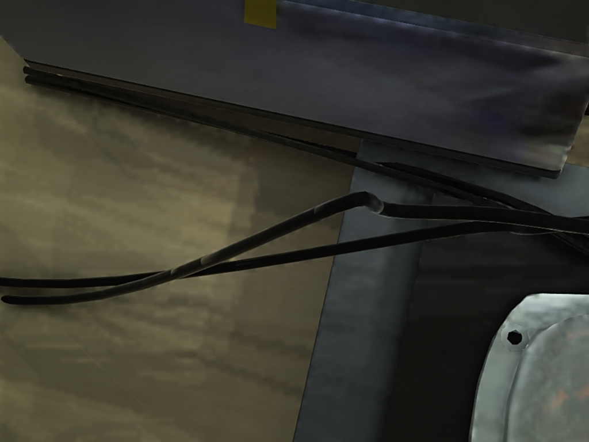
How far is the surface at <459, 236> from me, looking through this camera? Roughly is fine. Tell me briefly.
Estimated at 62 cm.
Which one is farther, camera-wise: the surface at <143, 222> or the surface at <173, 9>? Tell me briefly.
the surface at <143, 222>
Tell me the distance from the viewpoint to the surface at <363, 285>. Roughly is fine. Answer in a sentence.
It's 63 cm away.
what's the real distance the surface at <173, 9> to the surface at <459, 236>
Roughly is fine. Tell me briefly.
Somewhere around 22 cm.
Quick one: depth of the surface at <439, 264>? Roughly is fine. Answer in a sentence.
It's 61 cm away.
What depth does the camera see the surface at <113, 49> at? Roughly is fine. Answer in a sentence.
It's roughly 62 cm from the lens.
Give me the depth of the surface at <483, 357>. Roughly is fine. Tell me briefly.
Around 60 cm.
